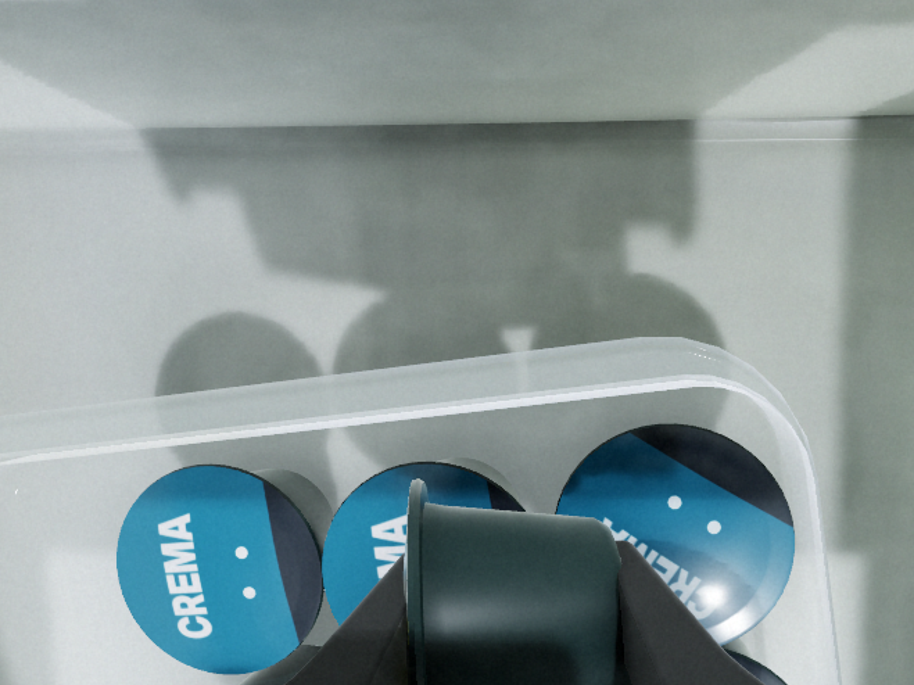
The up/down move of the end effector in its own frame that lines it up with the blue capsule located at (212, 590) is 2.2 cm down.
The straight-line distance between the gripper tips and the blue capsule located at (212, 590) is 6.2 cm.
